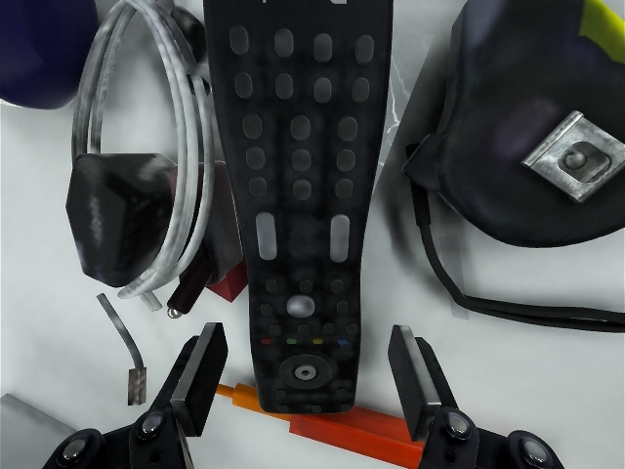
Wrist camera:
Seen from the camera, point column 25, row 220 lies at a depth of 0.189 meters.
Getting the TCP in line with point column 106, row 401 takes 0.163 meters left and 0.122 meters down.
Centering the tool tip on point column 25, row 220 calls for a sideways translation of 0.193 meters left.
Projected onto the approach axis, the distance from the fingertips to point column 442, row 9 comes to 0.038 meters.
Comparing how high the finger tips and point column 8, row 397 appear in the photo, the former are higher.
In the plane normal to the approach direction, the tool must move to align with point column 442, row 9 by 0.054 meters right and 0.128 meters up.
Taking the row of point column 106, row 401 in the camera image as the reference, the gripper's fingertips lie above it.
